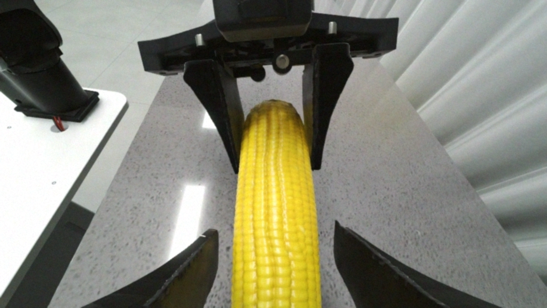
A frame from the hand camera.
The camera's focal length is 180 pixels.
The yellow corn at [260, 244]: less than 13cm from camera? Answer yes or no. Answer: yes
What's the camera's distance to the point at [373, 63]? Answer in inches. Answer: 22.4in
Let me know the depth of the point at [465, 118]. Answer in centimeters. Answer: 39.7cm
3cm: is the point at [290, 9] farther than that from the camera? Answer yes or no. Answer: yes
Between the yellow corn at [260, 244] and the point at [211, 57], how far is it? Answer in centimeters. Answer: 10.3cm
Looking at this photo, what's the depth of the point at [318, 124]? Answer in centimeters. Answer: 10.5cm
